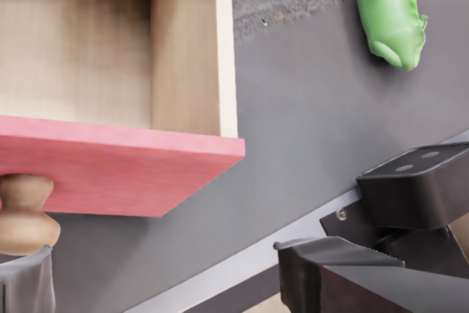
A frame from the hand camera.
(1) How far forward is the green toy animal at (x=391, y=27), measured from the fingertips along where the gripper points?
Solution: 0.184 metres
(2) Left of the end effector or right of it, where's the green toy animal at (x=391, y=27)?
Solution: right
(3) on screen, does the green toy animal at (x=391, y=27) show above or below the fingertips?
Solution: above
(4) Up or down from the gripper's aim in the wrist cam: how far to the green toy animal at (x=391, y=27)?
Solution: 0.041 metres up
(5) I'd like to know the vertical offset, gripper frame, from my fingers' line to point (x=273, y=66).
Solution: 0.022 metres up
